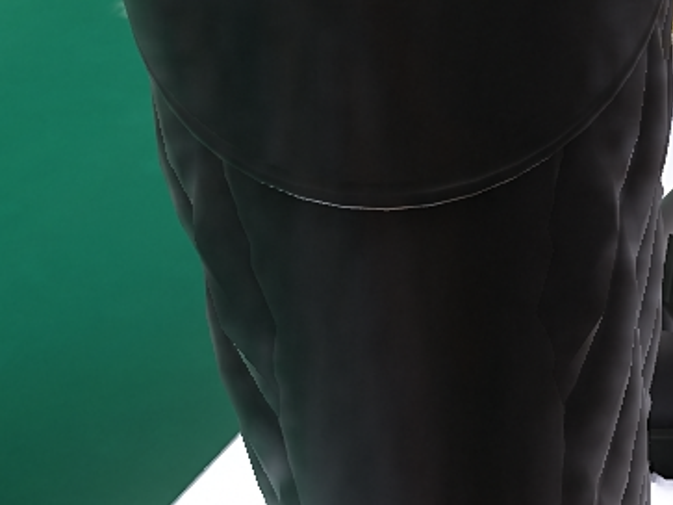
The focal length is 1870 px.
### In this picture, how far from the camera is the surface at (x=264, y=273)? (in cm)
13.3

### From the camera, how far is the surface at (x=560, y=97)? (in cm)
12.3

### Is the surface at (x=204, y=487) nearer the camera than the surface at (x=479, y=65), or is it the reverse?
surface at (x=479, y=65)

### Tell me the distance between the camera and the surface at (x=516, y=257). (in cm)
12.9

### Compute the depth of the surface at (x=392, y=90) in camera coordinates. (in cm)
11.5

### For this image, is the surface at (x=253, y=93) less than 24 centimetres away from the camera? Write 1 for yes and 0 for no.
1

